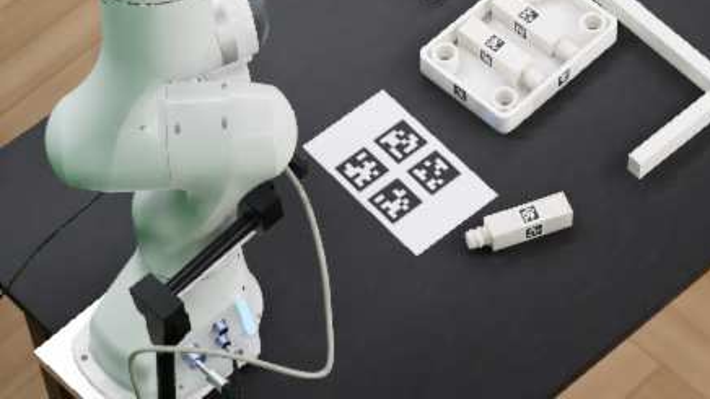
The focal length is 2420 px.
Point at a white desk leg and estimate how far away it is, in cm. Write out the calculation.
Location: (530, 222)
Opposite edges: (465, 242), (571, 206)
Size in the image = √((571 - 465)² + (242 - 206)²) = 112 px
True size ≈ 13.0 cm
Depth = focal length · true size / size in the image = 2420 · 13.0 / 112 = 280.9 cm
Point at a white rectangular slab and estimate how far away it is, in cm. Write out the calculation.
Location: (476, 95)
Opposite edges: (480, 0), (557, 90)
Size in the image = √((557 - 480)² + (90 - 0)²) = 118 px
True size ≈ 15.4 cm
Depth = focal length · true size / size in the image = 2420 · 15.4 / 118 = 315.8 cm
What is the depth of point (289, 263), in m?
2.818
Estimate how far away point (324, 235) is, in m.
2.840
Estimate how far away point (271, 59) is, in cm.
299.8
